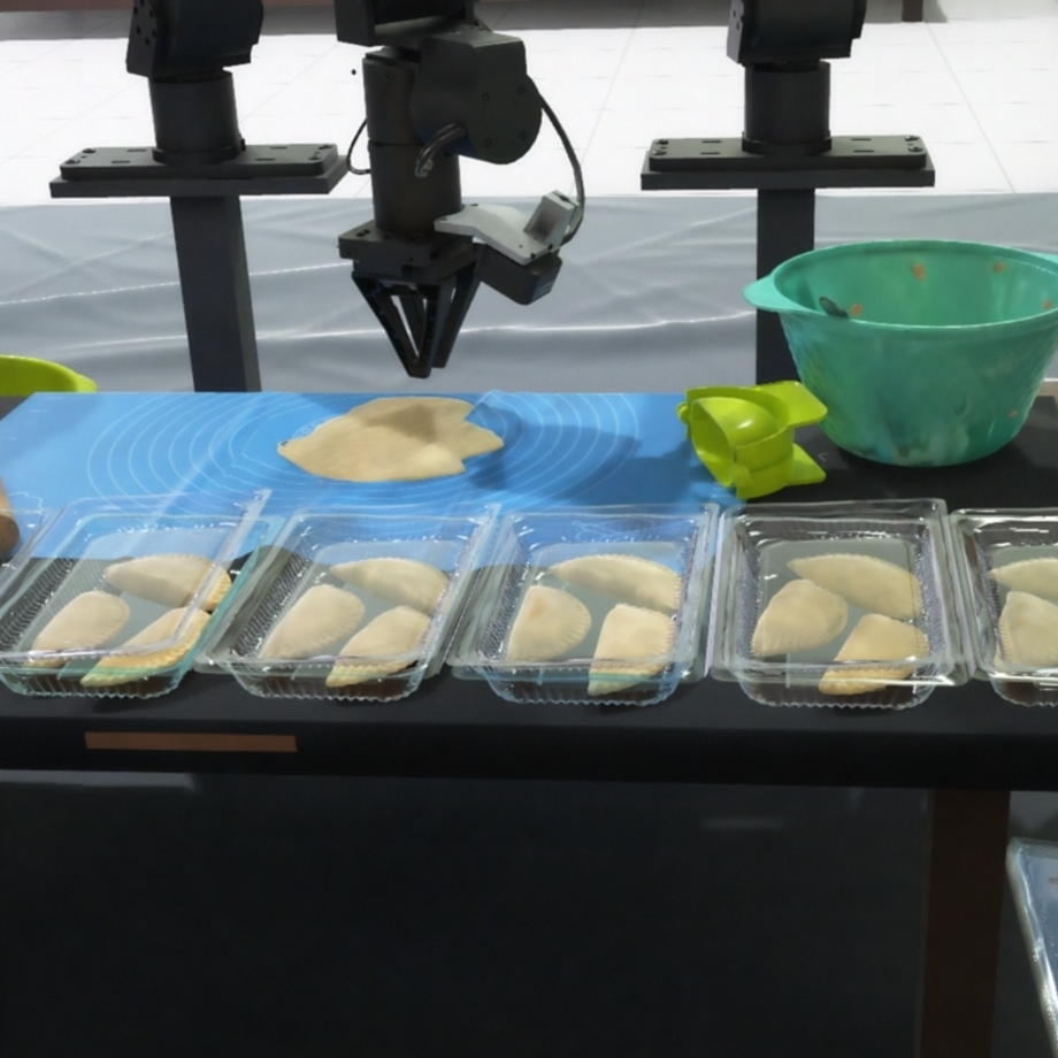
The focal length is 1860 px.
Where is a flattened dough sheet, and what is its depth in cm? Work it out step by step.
Location: (386, 431)
Opposite edges: (280, 442), (497, 435)
Size in pixels = √((497 − 280)² + (442 − 435)²) = 217 px
True size ≈ 14.0 cm
Depth = focal length × true size / size in pixels = 1860 × 14.0 / 217 = 120.0 cm
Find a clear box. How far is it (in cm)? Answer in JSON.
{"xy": [298, 592], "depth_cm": 95.2}
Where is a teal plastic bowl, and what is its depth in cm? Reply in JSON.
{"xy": [968, 363], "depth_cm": 105.8}
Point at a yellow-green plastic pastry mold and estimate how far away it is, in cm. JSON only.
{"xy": [753, 434], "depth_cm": 109.0}
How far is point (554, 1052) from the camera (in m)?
1.017
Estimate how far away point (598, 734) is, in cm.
85.5
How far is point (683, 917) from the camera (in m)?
1.118
